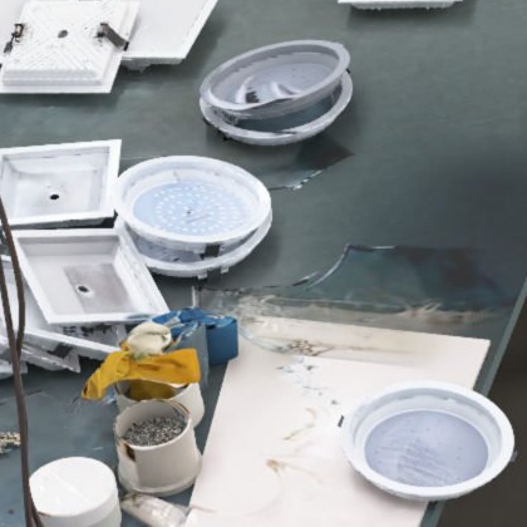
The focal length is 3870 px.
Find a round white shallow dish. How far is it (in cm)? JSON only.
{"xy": [469, 452], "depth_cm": 387.1}
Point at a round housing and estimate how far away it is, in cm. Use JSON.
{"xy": [244, 89], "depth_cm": 439.2}
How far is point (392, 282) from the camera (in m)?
4.12
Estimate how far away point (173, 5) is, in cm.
455.2
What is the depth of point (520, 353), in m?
4.77
